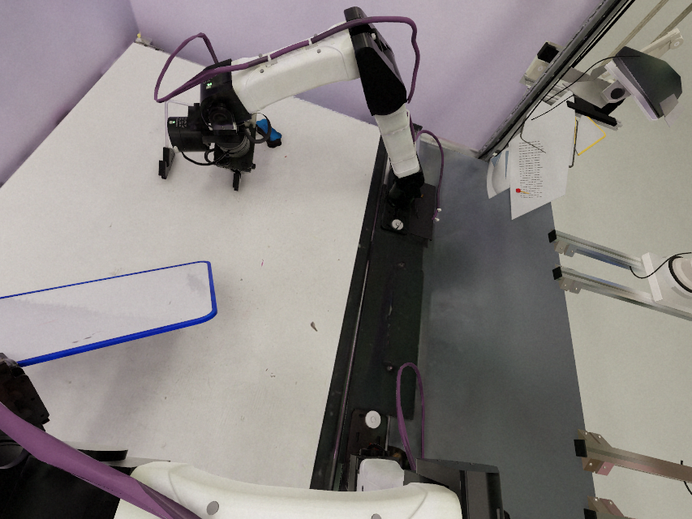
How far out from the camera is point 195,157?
78.8 centimetres

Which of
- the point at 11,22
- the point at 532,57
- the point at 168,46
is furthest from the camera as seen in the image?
the point at 168,46

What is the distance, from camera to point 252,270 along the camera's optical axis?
699mm

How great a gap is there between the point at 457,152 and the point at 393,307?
0.573 m

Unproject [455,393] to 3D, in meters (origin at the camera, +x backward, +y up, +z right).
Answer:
(-0.682, -0.277, 0.227)

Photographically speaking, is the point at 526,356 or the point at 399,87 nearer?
the point at 399,87

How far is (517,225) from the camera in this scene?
3.077 feet

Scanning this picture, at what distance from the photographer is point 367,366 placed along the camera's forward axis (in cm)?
66.5

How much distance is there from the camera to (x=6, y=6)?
586 mm

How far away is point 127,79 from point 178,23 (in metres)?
0.208

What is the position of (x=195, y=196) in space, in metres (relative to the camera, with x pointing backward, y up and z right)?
(-0.744, 0.138, -0.330)

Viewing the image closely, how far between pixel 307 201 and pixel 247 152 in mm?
189

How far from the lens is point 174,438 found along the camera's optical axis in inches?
21.48

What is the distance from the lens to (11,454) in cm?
22.4

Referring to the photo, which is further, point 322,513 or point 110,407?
point 110,407

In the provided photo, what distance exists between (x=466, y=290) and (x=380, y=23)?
675 millimetres

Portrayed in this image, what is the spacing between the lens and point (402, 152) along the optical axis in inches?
26.17
